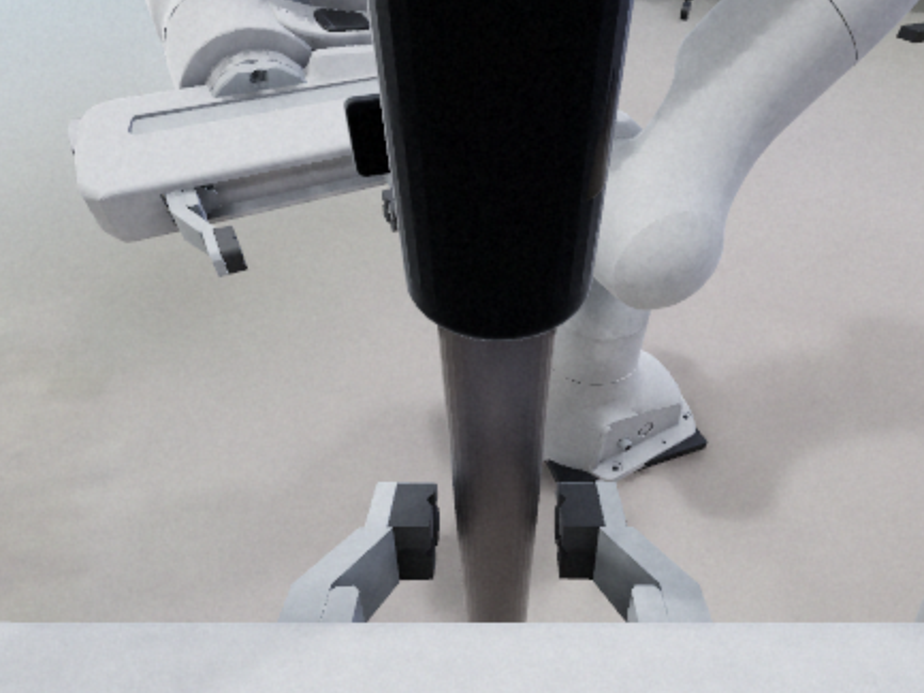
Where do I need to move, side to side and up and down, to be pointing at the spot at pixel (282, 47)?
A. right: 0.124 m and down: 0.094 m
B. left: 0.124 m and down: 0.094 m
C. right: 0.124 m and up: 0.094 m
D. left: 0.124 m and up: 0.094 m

D. left: 0.124 m and up: 0.094 m

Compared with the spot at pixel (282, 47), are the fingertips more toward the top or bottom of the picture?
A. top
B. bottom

B. bottom

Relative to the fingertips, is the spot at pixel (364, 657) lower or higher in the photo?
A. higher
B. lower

B. lower

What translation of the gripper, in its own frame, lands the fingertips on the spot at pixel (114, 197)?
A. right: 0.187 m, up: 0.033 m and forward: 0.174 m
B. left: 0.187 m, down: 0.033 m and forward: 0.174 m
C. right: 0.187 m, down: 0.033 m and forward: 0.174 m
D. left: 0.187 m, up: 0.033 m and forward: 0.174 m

D. left: 0.187 m, up: 0.033 m and forward: 0.174 m

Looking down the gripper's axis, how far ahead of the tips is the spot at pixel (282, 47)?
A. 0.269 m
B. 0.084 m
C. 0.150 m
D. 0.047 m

A. 0.269 m

